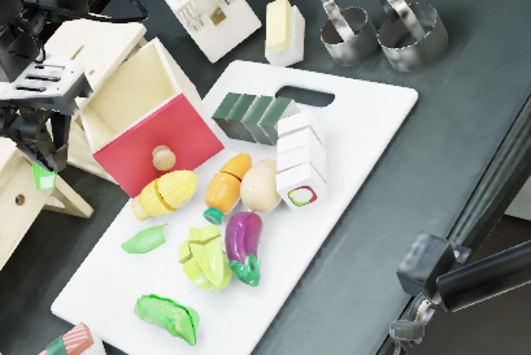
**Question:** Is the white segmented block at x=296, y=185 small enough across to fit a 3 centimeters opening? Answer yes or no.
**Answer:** No

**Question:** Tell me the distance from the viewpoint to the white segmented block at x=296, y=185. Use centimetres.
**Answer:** 86.2 centimeters from the camera.

